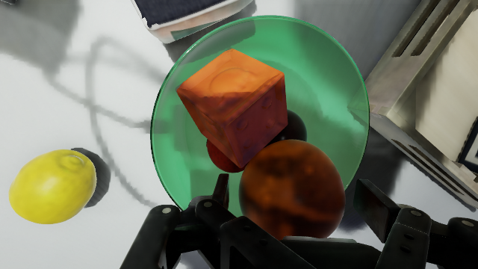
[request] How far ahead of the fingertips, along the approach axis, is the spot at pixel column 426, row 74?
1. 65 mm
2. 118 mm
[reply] 2.
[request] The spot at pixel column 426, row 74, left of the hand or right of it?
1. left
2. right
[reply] 2.
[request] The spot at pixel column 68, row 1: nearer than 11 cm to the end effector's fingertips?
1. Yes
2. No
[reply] 2.
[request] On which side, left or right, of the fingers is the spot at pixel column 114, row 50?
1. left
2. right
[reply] 1.
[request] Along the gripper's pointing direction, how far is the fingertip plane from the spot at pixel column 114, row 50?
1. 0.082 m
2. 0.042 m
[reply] 2.
